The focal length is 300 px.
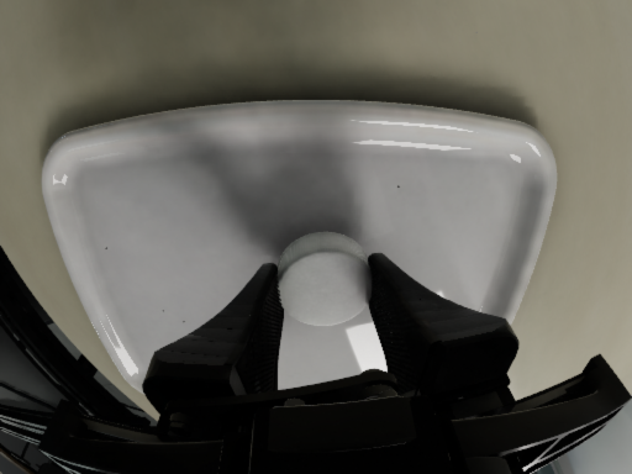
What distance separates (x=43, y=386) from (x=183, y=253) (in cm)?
34.1

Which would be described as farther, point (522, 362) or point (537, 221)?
point (522, 362)

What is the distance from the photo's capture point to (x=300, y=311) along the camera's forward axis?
0.122 meters

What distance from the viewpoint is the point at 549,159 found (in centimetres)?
10.7

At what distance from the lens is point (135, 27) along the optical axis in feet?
0.297

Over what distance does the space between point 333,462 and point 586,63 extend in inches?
7.70

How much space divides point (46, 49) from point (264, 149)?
0.438 ft

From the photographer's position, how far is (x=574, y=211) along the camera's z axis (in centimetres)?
13.3

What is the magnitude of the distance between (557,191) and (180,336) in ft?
0.764

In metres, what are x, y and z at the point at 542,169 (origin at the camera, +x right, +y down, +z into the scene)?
(0.106, -0.032, 0.111)

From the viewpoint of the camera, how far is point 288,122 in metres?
0.104

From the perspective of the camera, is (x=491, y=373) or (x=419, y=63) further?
(x=419, y=63)

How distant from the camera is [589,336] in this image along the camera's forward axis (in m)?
0.190

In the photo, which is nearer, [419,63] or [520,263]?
[419,63]

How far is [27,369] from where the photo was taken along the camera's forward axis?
0.715 feet

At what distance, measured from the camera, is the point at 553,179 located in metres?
0.111

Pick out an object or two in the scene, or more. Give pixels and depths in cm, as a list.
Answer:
- white bottle cap (343, 285): 11.7 cm

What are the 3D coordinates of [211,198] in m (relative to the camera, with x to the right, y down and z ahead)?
(-0.045, -0.017, 0.125)
